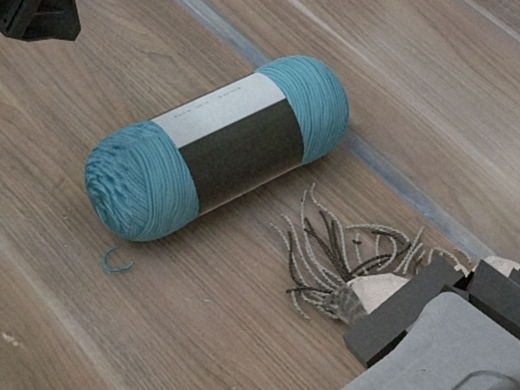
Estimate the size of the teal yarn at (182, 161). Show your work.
Real size: about 26.9 cm
Endpoints: (92, 207), (341, 83)
Apparent size = sqrt((341 - 92)^2 + (207 - 83)^2) = 278 px
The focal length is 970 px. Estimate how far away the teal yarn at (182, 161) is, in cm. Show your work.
Distance from the camera = focal length * real size / apparent size = 970 * 26.9 / 278 = 93.9 cm
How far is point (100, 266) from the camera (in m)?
0.912
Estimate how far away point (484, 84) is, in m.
1.102
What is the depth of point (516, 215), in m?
0.991
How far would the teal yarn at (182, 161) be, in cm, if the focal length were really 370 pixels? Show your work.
Distance from the camera = focal length * real size / apparent size = 370 * 26.9 / 278 = 35.8 cm
